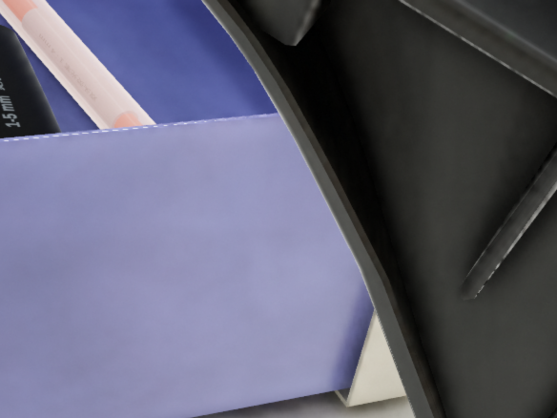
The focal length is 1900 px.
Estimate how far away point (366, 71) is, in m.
0.238
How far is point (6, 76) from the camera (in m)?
0.437
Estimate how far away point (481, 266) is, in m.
0.245
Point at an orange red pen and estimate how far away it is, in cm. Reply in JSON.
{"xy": [85, 67], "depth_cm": 46.3}
